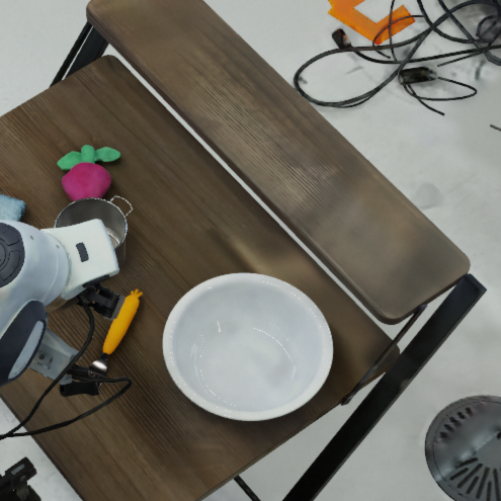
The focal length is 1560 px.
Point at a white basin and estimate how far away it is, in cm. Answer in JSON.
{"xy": [232, 355], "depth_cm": 199.4}
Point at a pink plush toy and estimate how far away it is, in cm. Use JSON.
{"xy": [87, 178], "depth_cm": 209.9}
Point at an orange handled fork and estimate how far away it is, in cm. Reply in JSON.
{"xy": [99, 370], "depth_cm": 199.6}
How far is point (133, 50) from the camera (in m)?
2.092
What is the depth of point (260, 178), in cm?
197.9
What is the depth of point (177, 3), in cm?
213.3
